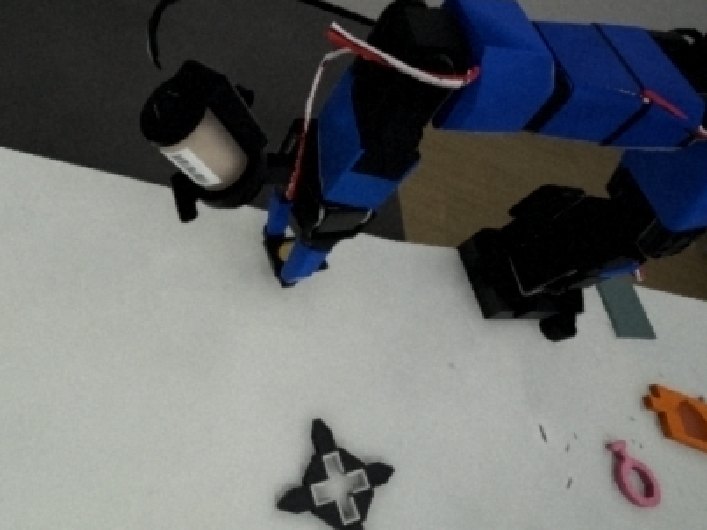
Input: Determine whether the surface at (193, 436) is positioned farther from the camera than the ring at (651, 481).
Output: no
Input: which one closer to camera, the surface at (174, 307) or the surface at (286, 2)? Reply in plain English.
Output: Should be the surface at (174, 307).
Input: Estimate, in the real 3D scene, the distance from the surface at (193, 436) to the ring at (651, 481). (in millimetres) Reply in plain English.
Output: Looks like 378 millimetres.
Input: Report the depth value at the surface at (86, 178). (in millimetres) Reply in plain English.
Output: Roughly 283 millimetres from the viewpoint.
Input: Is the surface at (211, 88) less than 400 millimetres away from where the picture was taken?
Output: yes
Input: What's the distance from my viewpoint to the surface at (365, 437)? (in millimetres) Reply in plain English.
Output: Looks like 304 millimetres.
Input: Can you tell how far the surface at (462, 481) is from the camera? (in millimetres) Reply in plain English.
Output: Maybe 328 millimetres.
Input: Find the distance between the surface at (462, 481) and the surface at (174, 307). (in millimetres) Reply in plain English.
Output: Just about 247 millimetres.
